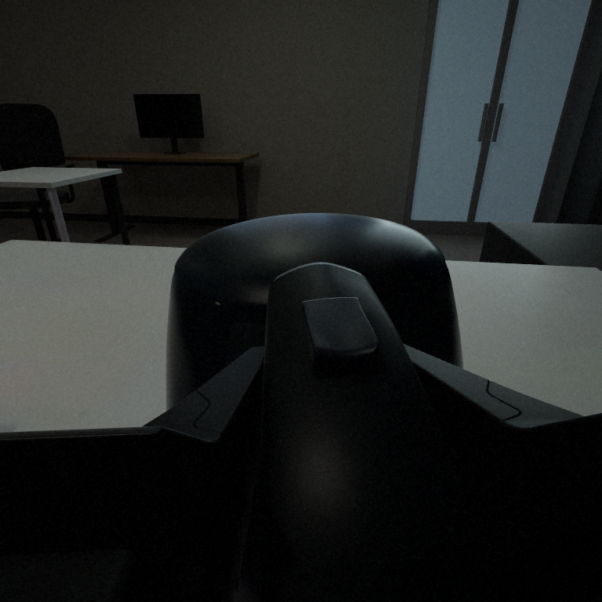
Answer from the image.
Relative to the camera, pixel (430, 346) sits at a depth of 5 in.
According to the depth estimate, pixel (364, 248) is 5 in from the camera.
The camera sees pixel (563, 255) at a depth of 39 in.
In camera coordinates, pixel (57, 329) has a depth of 20 in.
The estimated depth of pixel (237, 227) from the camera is 7 in.
